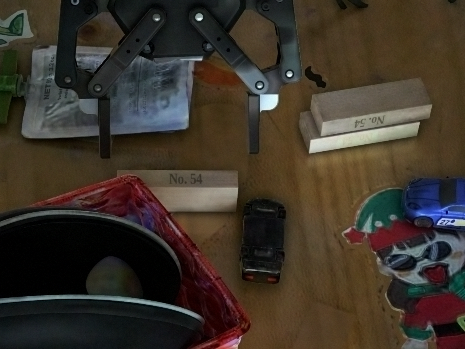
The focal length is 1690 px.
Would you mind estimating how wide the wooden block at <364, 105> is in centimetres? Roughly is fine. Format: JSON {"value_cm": 3}
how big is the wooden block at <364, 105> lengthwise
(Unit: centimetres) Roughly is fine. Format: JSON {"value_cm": 8}
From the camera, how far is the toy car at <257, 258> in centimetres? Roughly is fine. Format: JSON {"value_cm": 102}
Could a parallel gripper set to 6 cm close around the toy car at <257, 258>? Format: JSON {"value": true}
